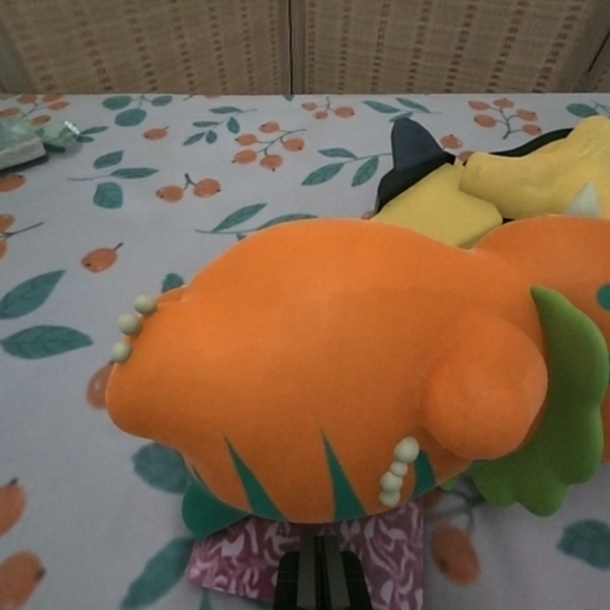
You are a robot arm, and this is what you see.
The orange plush animal toy near (263, 338) vs the spot at pixel (543, 454), which is nearer the lens?
the orange plush animal toy near (263, 338)
i need the depth for the spot at pixel (76, 197)
28.7 cm
Can you see whether the spot at pixel (404, 528) or the spot at pixel (570, 376) is farther from the camera?
the spot at pixel (404, 528)
